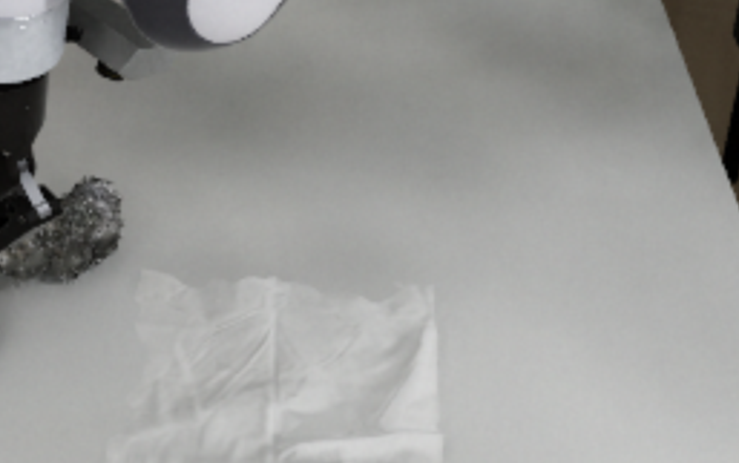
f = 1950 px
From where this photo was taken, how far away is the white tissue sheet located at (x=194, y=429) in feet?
Roughly 4.0 ft

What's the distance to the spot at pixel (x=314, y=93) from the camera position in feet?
Roughly 5.1 ft

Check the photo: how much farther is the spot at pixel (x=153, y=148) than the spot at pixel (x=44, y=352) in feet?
Roughly 0.7 ft

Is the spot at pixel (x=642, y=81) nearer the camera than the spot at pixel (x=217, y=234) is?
No

